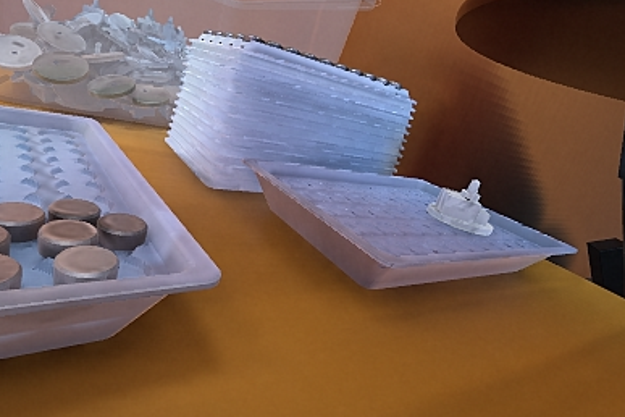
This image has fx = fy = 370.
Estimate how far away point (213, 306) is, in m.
0.101
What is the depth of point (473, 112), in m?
0.947
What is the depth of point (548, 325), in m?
0.144
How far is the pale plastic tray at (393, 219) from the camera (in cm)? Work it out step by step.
True span ≈ 12.3 cm
Edge pixels: (284, 220), (558, 254)
Span in pixels = √((558 - 284)² + (254 - 220)²) = 276 px
Distance = focal length × true span / span in pixels = 370 × 12.3 / 276 = 16.5 cm
